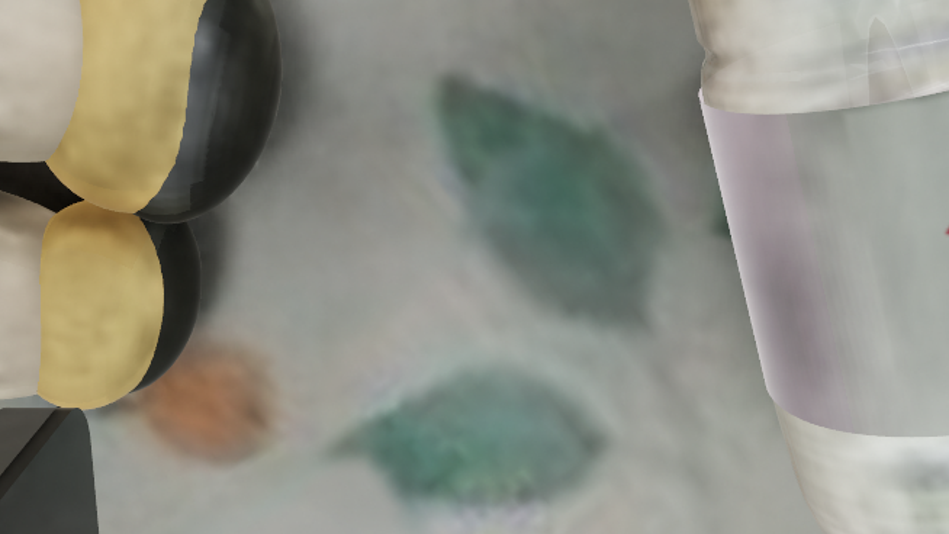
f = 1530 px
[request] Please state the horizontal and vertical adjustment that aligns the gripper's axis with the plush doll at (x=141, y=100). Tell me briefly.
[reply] Go 5.1 centimeters left and 2.8 centimeters up.
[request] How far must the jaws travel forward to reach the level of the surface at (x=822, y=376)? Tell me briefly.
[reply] 4.2 centimeters forward.
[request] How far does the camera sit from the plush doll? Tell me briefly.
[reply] Close to 19.7 centimeters.
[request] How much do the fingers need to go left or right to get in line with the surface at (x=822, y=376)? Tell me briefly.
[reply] 3.6 centimeters right or so.
